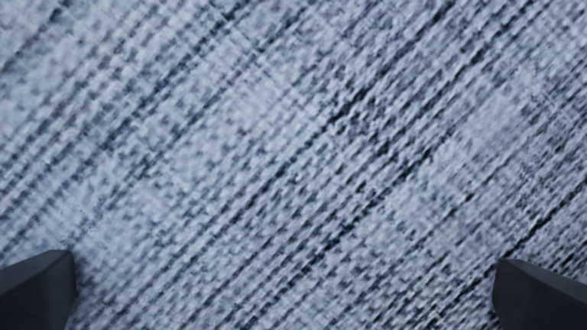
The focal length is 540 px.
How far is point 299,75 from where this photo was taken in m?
0.102

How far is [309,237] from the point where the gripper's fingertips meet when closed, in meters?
0.009

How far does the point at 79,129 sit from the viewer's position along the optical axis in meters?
0.101

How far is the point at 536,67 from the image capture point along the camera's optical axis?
106mm

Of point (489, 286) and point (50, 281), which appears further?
point (489, 286)

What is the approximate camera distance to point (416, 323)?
0.377 feet

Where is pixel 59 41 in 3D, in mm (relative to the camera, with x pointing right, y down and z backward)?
(-42, -22, -98)

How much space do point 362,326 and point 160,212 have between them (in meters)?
0.049

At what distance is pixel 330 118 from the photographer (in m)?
0.104

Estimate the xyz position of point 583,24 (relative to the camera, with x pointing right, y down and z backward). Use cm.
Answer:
(5.7, -2.7, -10.5)

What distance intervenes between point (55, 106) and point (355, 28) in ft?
0.189

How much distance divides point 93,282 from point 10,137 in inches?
1.26

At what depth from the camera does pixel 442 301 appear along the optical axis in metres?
0.114

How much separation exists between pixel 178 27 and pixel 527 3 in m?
0.066

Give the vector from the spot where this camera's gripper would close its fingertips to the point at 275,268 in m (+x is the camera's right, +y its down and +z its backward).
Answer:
(-0.003, -0.002, 0.000)

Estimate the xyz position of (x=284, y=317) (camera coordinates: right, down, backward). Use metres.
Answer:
(-0.002, 0.032, -0.112)

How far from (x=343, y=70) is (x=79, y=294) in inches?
2.68

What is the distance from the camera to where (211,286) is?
0.356 ft

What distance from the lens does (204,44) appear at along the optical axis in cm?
10.0

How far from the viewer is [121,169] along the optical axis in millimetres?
103

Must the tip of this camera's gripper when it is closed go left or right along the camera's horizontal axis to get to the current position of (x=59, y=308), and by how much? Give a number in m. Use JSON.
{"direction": "left", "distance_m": 0.042}

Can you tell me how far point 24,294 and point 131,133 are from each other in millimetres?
34
